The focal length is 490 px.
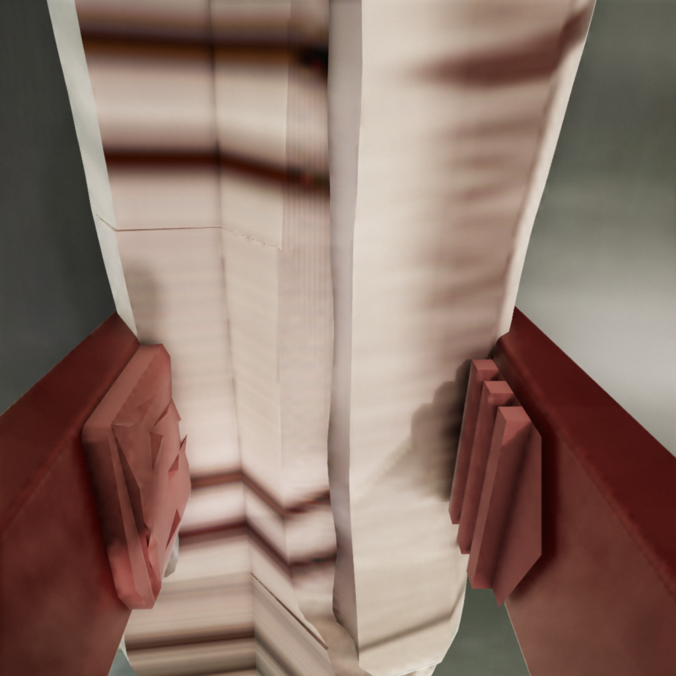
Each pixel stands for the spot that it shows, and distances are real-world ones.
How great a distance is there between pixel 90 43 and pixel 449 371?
0.133 ft

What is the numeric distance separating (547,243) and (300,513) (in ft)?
0.30

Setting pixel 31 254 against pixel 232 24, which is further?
pixel 31 254

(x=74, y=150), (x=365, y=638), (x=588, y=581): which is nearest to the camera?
(x=588, y=581)

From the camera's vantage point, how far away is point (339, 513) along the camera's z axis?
0.06 metres

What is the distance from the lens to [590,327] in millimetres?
123

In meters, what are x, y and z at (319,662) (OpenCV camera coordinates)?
(-0.002, 0.041, 0.062)

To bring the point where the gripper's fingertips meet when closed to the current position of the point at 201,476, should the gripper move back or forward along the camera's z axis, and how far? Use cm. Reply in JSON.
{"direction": "back", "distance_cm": 2.2}

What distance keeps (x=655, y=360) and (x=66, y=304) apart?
0.16 meters

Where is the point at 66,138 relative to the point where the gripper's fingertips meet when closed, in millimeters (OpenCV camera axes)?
(-61, -44, 35)

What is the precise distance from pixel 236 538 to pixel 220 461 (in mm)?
13

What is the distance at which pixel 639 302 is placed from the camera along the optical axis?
12.0 cm

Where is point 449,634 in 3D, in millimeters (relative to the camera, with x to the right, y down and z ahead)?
(15, 40, 66)

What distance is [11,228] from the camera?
12.5 centimetres

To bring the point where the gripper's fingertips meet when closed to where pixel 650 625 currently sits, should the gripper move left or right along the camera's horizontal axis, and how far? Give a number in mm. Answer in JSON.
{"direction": "right", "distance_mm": 19}

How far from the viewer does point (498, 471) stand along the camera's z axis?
4.1 cm

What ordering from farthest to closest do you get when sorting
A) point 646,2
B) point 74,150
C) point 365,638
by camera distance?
point 74,150 > point 646,2 > point 365,638

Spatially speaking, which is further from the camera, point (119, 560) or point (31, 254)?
point (31, 254)

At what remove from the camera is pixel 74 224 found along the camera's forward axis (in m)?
0.12

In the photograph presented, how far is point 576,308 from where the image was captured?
0.399 feet

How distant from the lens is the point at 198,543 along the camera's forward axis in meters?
0.06

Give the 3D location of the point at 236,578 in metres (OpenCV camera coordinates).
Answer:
(-0.014, 0.034, 0.068)

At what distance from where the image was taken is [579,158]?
4.23 inches

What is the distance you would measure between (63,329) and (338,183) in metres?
0.12

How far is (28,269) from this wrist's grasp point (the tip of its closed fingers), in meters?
0.10

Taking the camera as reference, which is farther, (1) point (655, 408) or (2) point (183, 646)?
(1) point (655, 408)

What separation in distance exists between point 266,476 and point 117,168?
34 mm
